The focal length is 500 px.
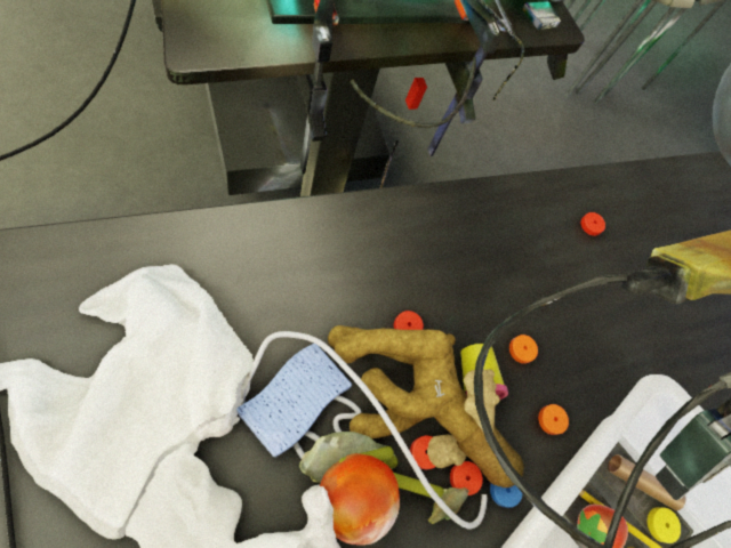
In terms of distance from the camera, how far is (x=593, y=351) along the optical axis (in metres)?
0.633

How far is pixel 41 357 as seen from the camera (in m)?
0.504

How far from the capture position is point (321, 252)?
61.1 cm

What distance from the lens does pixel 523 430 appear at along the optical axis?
572mm

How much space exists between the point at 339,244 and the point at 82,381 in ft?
1.007

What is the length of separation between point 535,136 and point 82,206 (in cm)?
146.4

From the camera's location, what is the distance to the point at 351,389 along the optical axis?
21.71 inches

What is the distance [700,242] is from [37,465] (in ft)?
1.852

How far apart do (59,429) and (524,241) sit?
0.576 meters

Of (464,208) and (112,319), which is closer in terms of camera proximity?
(112,319)

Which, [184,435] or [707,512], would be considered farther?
[707,512]

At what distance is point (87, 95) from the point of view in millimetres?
1474

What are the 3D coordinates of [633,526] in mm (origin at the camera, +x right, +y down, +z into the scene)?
(284, 268, 514)

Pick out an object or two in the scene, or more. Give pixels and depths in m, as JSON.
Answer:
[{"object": "white cord", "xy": [409, 458], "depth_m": 0.478}, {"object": "white cloth", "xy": [155, 372], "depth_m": 0.502}, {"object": "black cable", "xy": [7, 489], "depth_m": 0.448}, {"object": "blue sponge", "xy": [281, 427], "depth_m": 0.504}, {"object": "yellow disc", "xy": [657, 516], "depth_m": 0.517}]

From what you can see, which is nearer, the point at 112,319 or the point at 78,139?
the point at 112,319

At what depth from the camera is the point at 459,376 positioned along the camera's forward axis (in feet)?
1.913

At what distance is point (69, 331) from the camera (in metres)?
0.519

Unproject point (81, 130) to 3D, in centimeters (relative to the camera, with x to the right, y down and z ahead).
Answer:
(-78.9, -40.0, 142.6)
